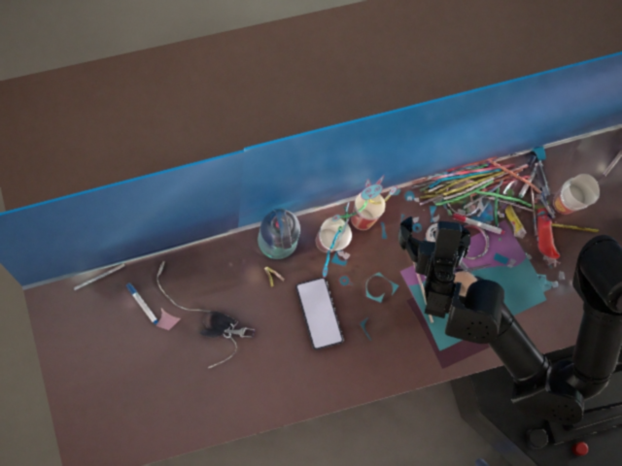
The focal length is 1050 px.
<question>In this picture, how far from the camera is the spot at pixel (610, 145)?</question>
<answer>Roughly 262 centimeters from the viewpoint.</answer>
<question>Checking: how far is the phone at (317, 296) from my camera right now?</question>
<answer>It's roughly 245 centimeters from the lens.</answer>
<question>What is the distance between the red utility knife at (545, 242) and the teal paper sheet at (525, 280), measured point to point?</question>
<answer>Roughly 10 centimeters in a straight line.</answer>
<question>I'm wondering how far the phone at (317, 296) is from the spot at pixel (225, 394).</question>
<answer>Estimated: 31 centimeters.</answer>
